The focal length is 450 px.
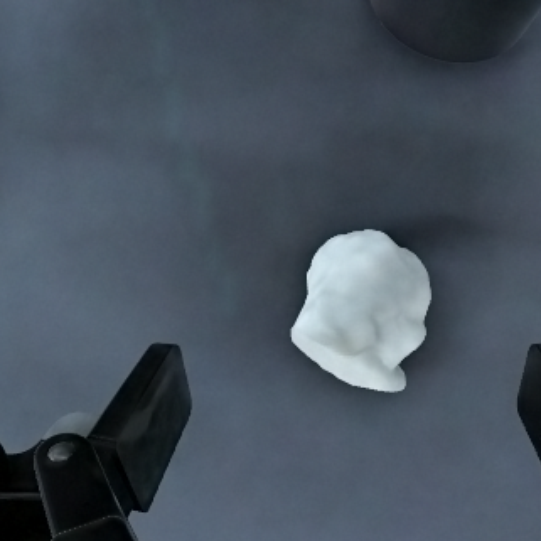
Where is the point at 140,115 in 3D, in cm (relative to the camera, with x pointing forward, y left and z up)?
(19.1, 6.0, 6.7)

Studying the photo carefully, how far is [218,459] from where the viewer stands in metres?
0.186

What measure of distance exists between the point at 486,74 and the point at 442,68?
0.020 m

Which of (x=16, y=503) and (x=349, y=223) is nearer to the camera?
(x=16, y=503)

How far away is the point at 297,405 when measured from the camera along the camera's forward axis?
0.589ft

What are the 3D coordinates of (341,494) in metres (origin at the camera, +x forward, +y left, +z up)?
(0.177, -0.027, -0.096)

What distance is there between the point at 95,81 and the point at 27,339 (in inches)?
5.00

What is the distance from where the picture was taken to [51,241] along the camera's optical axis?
19.9 centimetres

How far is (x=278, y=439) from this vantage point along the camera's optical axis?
181mm

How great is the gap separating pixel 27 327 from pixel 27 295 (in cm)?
1.5

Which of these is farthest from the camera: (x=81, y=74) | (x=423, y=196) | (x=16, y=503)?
(x=81, y=74)

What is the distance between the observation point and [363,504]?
175 millimetres

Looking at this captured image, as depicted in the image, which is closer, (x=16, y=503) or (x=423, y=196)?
(x=16, y=503)

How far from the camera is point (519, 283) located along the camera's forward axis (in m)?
0.163

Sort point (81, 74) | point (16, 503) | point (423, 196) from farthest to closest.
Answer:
point (81, 74) > point (423, 196) > point (16, 503)

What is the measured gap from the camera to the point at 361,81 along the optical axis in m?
0.174

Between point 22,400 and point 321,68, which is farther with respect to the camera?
point 22,400

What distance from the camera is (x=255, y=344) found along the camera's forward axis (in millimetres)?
182

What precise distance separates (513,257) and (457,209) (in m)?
0.030

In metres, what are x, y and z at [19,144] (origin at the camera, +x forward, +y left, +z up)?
(0.203, 0.131, 0.059)

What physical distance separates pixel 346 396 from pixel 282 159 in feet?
0.325

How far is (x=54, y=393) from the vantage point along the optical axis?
19.9cm
